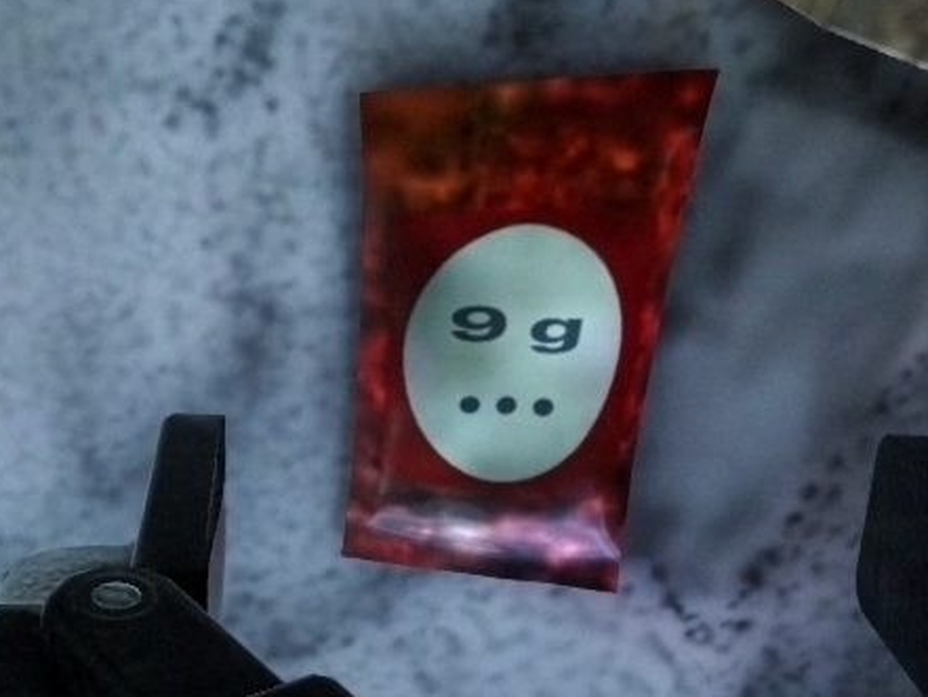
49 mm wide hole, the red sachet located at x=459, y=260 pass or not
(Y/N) Y.
